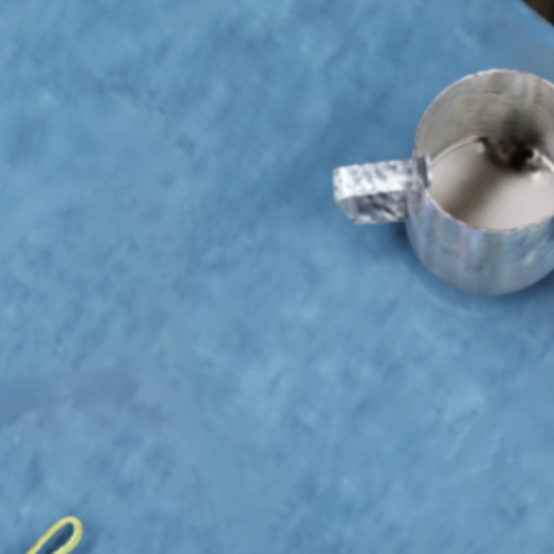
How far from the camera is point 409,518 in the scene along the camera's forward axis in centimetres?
49.3

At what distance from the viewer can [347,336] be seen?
51.4cm

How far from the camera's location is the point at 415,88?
0.536 m

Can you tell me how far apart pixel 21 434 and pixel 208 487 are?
8.4 centimetres

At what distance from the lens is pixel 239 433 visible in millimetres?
510

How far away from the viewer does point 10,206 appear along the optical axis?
547 mm

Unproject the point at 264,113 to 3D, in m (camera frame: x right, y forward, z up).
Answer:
(-0.006, 0.542, 0.071)

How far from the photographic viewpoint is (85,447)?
516 millimetres

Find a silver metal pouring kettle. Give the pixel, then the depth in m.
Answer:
(511, 169), 0.520 m

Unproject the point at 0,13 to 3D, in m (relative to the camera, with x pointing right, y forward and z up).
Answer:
(-0.126, 0.570, 0.120)

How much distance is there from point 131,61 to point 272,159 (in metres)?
0.080

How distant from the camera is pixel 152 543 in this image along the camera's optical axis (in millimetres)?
503

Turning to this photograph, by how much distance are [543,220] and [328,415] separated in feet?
0.412

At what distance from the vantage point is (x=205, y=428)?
0.512 metres
